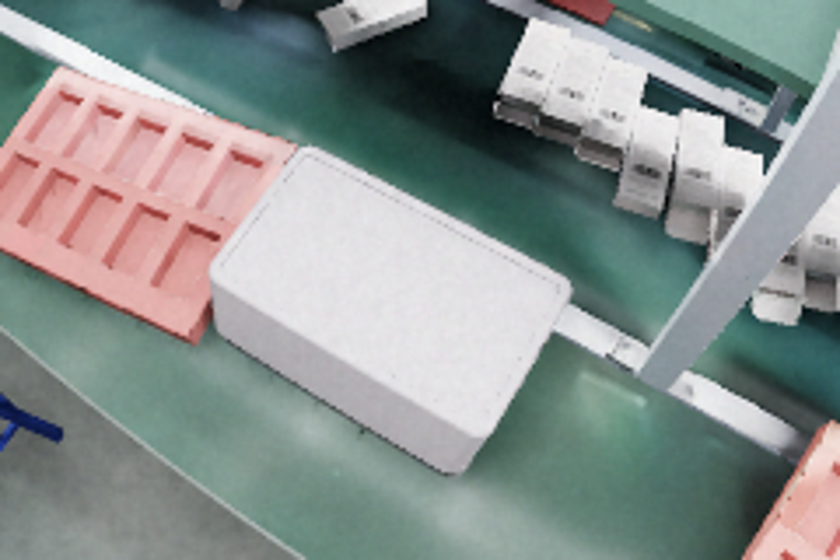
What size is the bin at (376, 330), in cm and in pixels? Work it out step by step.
Physical size ~ 36.1 cm
Edge pixels: (242, 220), (521, 387)
Apparent size = sqrt((521 - 242)**2 + (387 - 220)**2) = 325 px
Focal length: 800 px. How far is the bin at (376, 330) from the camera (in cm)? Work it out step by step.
Distance from the camera = focal length * physical size / apparent size = 800 * 36.1 / 325 = 88.9 cm
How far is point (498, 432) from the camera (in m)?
0.89
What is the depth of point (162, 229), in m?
1.02
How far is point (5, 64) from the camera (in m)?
1.21
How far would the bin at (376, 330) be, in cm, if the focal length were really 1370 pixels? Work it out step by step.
Distance from the camera = focal length * physical size / apparent size = 1370 * 36.1 / 325 = 152.2 cm
